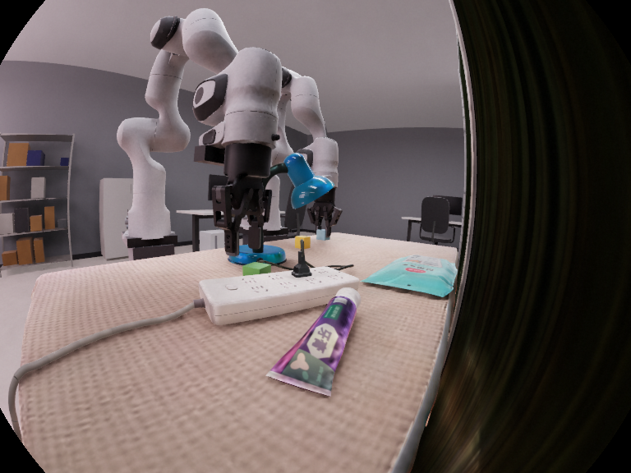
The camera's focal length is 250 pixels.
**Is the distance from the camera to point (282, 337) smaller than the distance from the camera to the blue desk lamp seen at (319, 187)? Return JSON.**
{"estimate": true}

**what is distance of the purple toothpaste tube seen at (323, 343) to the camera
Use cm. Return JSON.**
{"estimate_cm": 20.7}

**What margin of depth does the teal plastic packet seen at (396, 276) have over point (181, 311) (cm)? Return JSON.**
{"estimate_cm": 18.2}

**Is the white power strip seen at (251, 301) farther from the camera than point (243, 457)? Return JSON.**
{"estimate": true}

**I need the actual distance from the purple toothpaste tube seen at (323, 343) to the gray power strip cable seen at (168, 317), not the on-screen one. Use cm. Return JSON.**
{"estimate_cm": 17.9}

